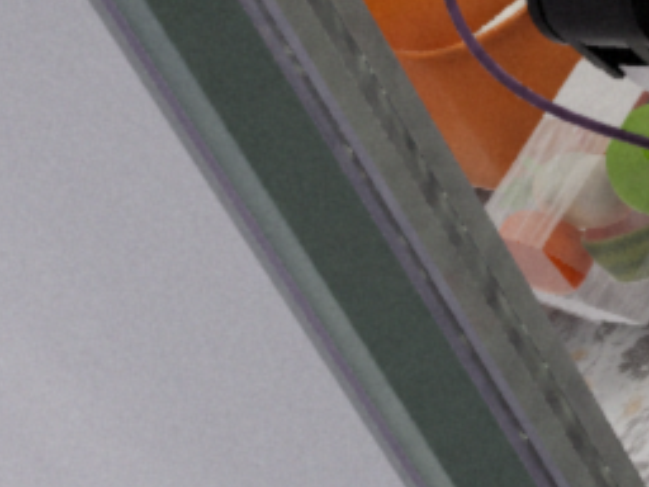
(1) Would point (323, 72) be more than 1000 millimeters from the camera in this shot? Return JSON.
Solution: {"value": false}
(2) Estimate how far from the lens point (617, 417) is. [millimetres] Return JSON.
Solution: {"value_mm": 1531}
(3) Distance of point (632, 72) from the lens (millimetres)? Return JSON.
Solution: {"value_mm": 1222}
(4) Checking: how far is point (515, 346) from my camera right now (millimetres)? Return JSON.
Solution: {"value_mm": 869}
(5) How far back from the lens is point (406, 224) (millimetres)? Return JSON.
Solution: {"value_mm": 829}
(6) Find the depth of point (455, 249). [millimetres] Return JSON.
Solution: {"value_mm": 838}
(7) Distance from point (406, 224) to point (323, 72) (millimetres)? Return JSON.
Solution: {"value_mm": 71}
